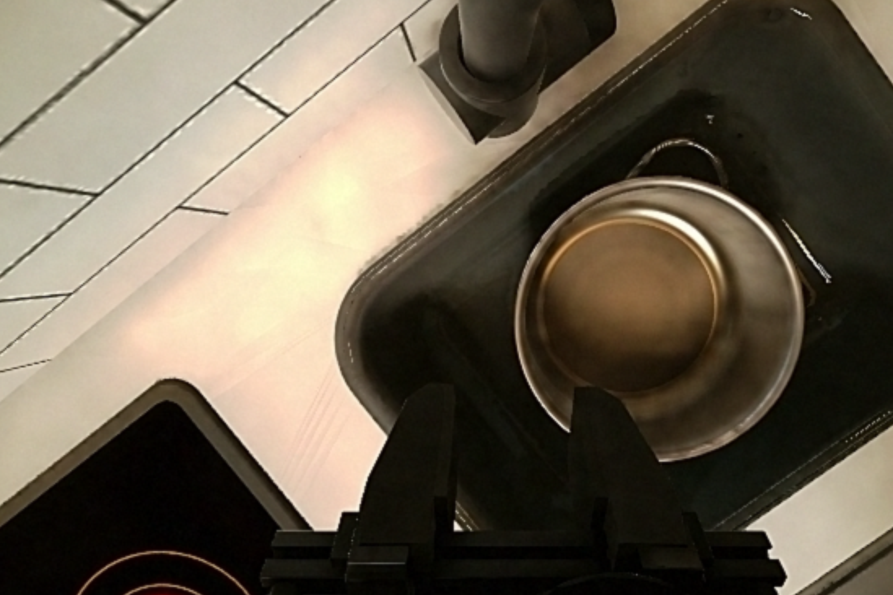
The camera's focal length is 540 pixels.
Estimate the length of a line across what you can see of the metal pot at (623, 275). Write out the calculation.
Actual span ≈ 12.2 cm
Opposite edges: (542, 406), (776, 230)
Span in the image = √((776 - 542)² + (406 - 230)²) = 293 px
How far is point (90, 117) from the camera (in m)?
0.12
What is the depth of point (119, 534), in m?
0.23
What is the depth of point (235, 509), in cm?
22.7
